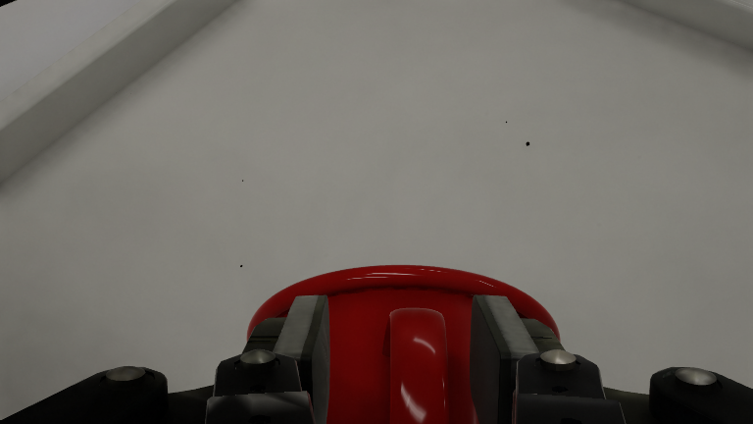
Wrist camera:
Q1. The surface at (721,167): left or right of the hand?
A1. right

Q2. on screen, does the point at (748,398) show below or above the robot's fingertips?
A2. below

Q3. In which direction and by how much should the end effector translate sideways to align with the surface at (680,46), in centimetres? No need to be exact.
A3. right 15

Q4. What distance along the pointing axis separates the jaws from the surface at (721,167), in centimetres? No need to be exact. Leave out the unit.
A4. 20

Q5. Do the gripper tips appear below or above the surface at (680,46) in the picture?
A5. below

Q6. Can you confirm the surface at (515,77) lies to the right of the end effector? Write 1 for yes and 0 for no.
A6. 1

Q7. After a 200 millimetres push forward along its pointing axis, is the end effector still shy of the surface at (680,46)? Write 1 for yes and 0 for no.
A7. 1

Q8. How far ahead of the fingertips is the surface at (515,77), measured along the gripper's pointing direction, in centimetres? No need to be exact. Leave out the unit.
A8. 24

